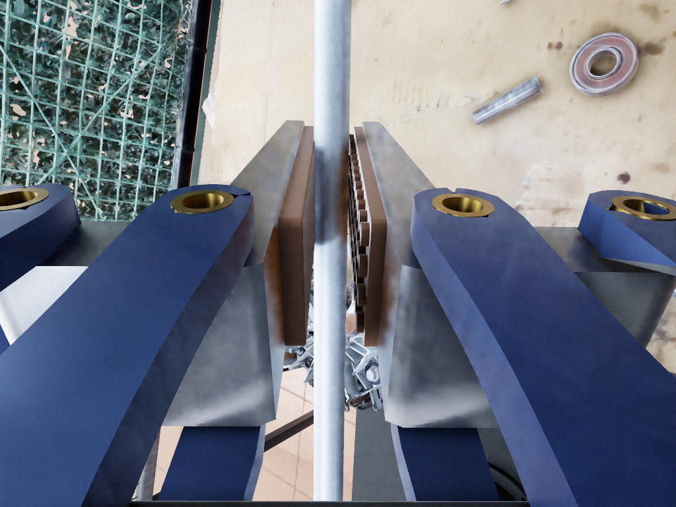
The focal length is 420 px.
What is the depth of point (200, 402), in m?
0.048
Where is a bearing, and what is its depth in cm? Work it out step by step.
Pixel: (587, 51)
Endpoints: (583, 43), (625, 85)
Apparent size = √((625 − 583)² + (85 − 43)²) = 59 px
Actual size ≈ 4.1 cm
Depth = focal length × actual size / apparent size = 420 × 4.1 / 59 = 29.2 cm
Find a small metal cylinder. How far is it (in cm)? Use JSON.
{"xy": [522, 95], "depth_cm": 31.9}
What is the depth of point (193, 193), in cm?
4.3
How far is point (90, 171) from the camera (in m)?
0.565
